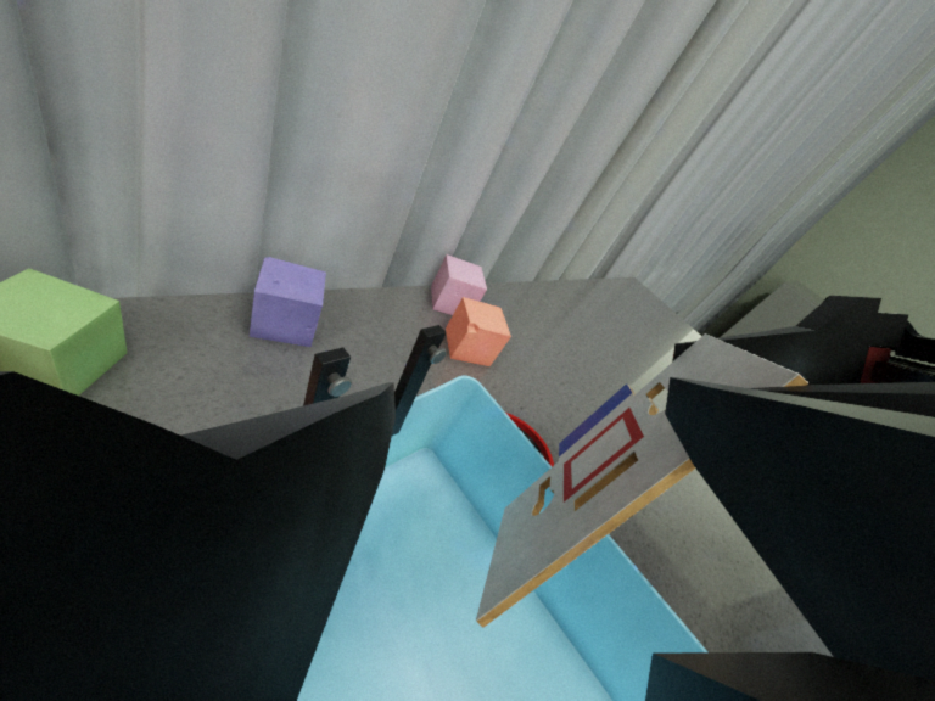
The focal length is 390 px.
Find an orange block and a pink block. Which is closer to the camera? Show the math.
Orange block: pixel (485, 324), depth ≈ 49.8 cm
Pink block: pixel (466, 278), depth ≈ 55.9 cm
Compare the depths: 49.8 < 55.9
Closer to the camera: orange block
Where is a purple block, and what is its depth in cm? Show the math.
Position in the image: (294, 286)
Endpoints: (281, 341), (294, 264)
Apparent size = √((294 - 281)² + (341 - 264)²) = 78 px
True size ≈ 8.3 cm
Distance = focal length · true size / apparent size = 390 · 8.3 / 78 = 41.5 cm
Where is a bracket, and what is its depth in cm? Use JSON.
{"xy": [403, 402], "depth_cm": 27.2}
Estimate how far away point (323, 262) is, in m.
0.476
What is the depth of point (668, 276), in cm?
137.2
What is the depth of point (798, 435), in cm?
6.2
